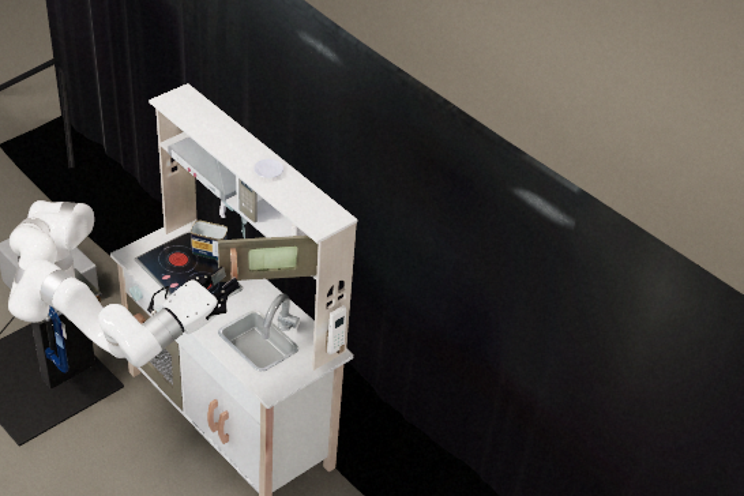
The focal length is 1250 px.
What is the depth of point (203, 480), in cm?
358.1
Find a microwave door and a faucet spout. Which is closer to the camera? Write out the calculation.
Microwave door: at (300, 248), depth ≈ 291.9 cm
Faucet spout: at (286, 316), depth ≈ 328.9 cm
Depths: 291.9 < 328.9
Closer to the camera: microwave door
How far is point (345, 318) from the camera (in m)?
3.119
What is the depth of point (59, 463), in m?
3.604
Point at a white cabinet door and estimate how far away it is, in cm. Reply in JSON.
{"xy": [237, 431], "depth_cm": 340.4}
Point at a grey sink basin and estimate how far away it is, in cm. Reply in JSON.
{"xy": [248, 330], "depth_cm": 337.7}
